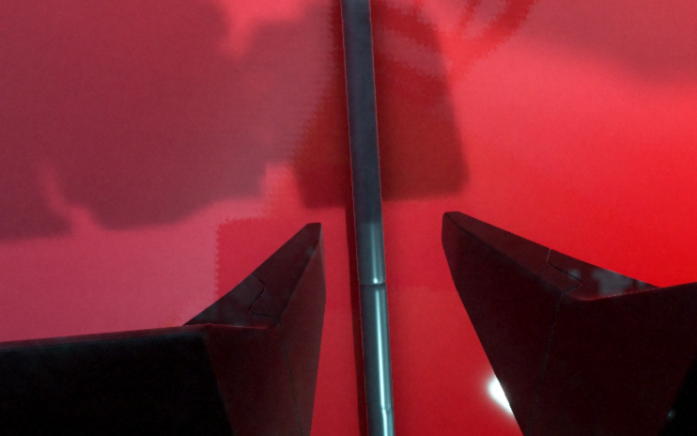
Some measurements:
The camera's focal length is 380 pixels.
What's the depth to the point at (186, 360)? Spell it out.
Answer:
four centimetres
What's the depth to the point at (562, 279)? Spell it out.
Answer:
six centimetres
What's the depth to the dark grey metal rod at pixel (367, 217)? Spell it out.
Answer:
fourteen centimetres
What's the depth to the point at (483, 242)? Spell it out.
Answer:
eight centimetres
